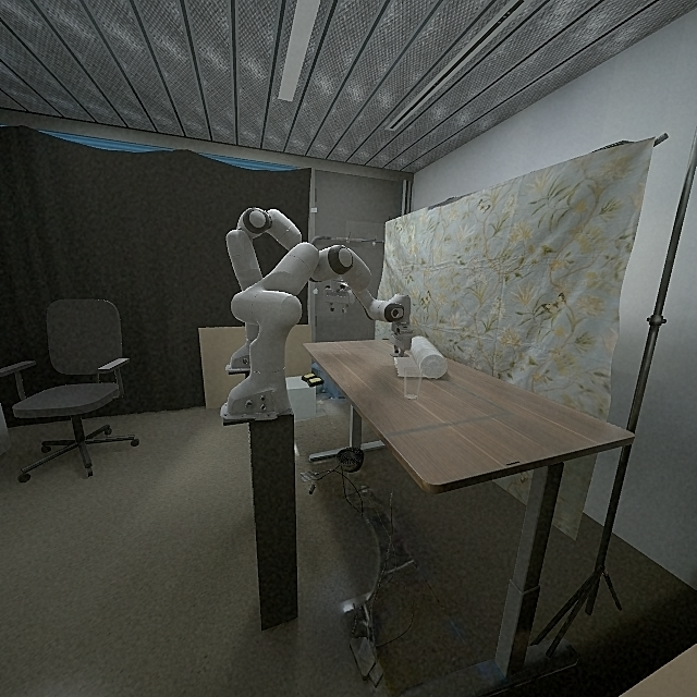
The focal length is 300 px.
closest between the clear plastic cup seen at x=410, y=379 and pixel x=53, y=570 - the clear plastic cup seen at x=410, y=379
closest between pixel x=272, y=85 and pixel x=314, y=612 - pixel x=314, y=612
closest between pixel x=329, y=640 and pixel x=488, y=180 - pixel x=329, y=640
